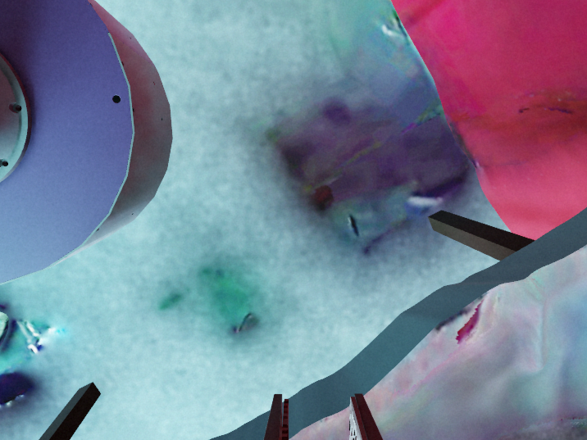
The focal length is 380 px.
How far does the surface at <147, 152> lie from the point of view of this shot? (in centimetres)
68.5 centimetres.

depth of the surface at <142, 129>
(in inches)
25.1 inches.

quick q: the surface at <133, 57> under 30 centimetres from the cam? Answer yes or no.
No.

